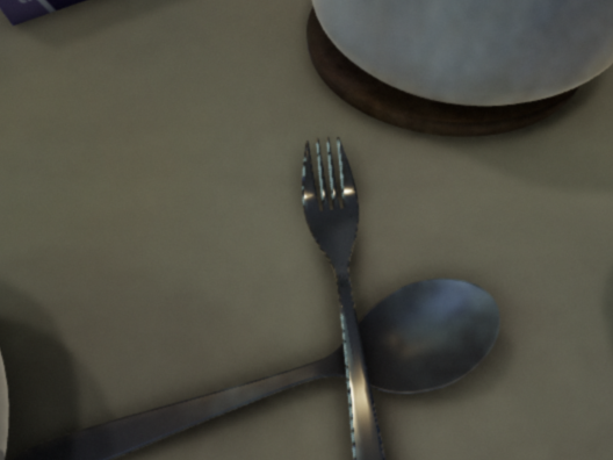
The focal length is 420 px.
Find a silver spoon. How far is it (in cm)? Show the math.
Pixel: (413, 335)
Edge pixels: (421, 280), (442, 386)
Apparent size = sqrt((442 - 421)^2 + (386 - 280)^2) = 108 px
Physical size: about 4.0 cm
Depth = focal length * physical size / apparent size = 420 * 4.0 / 108 = 15.6 cm
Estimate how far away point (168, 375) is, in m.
0.167
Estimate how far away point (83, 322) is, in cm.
17.9
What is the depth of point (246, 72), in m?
0.270
